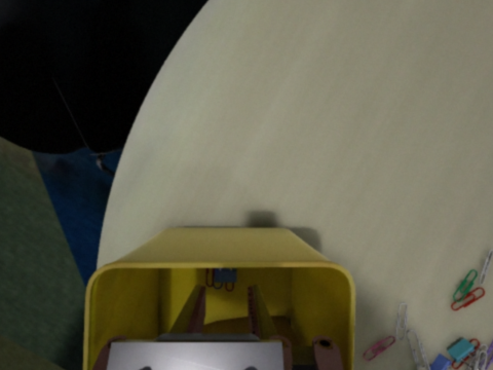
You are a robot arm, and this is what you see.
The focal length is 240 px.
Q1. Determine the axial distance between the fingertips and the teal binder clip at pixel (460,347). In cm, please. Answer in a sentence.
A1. The approach depth from the fingertips to the teal binder clip at pixel (460,347) is about 5 centimetres.

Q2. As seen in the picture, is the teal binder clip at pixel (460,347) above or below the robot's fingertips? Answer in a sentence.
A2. The teal binder clip at pixel (460,347) appears below the robot's fingertips in the picture.

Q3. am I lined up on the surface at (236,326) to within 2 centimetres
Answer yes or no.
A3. no

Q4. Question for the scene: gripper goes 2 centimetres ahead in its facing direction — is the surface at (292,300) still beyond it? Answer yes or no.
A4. yes

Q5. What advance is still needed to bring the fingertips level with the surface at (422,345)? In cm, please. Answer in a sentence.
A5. The approach depth from the fingertips to the surface at (422,345) is about 5 centimetres.

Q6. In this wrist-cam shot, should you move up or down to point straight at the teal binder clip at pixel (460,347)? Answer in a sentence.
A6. For pointing at the teal binder clip at pixel (460,347), the required shift in the wrist image is down.

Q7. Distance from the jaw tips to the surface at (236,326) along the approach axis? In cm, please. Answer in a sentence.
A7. The surface at (236,326) lies ahead of the gripper tips, along the gripper axis, by 4 centimetres.

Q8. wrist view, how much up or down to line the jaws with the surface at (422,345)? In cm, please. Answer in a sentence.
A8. In the gripper frame, the vertical correction needed to align with the surface at (422,345) is 7 centimetres down.

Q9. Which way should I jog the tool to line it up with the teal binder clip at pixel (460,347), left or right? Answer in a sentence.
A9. From the hand's current position, the teal binder clip at pixel (460,347) is to the right.

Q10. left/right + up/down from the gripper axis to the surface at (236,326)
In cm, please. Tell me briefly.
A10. Move 1 centimetre right and 4 centimetres down.

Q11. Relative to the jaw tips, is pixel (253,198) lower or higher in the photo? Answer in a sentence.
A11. Pixel (253,198) is higher in the photo.

